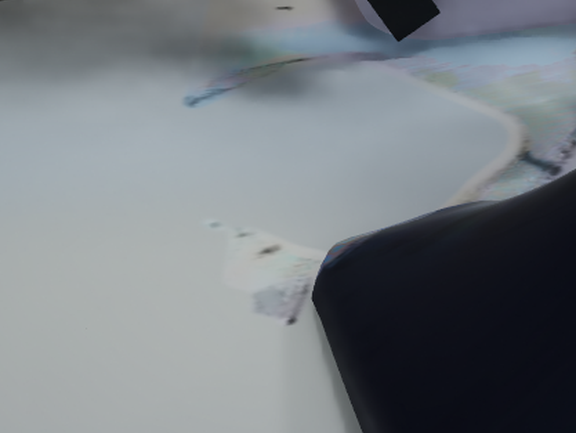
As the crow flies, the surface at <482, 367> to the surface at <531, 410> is 4.1 centimetres.
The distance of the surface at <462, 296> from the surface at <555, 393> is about 9.5 centimetres.
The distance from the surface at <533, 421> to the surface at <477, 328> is 7.3 centimetres.
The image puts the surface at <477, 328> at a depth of 104.3 centimetres.
